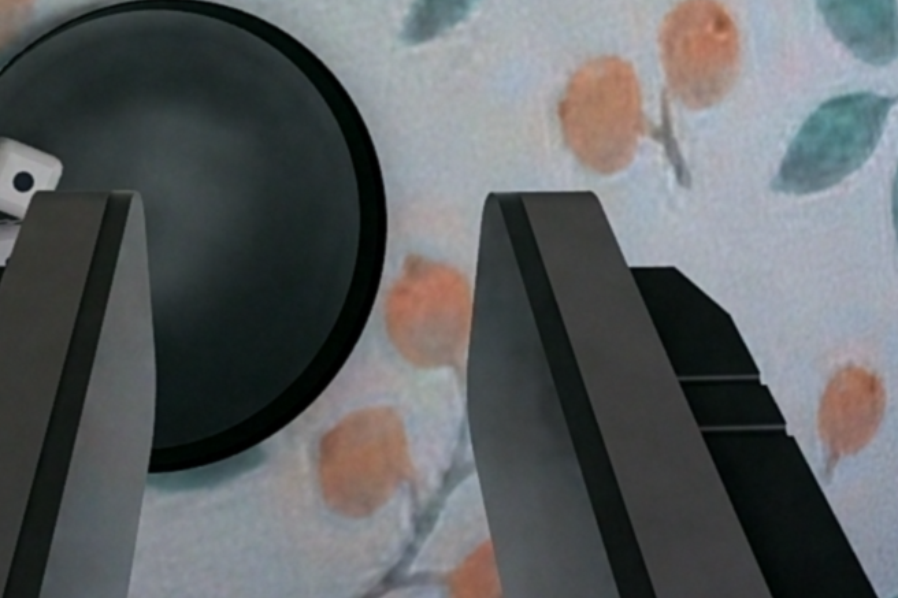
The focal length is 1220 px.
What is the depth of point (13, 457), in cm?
6.0
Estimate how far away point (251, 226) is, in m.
0.228
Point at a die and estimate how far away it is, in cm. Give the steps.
Location: (2, 164)
Endpoints: (3, 211), (30, 146)
Size in pixels = √((30 - 3)² + (211 - 146)²) = 70 px
True size ≈ 1.2 cm
Depth = focal length · true size / size in pixels = 1220 · 1.2 / 70 = 20.9 cm
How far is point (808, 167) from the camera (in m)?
0.289
